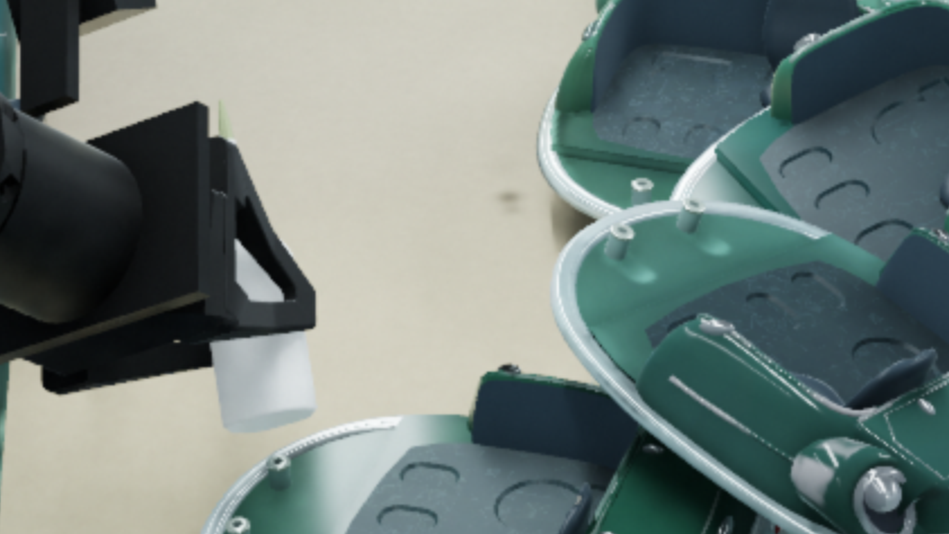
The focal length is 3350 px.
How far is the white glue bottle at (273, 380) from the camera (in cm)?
116.4
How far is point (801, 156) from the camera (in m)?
1.238
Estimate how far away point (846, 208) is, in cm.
121.1
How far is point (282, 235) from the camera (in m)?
1.350
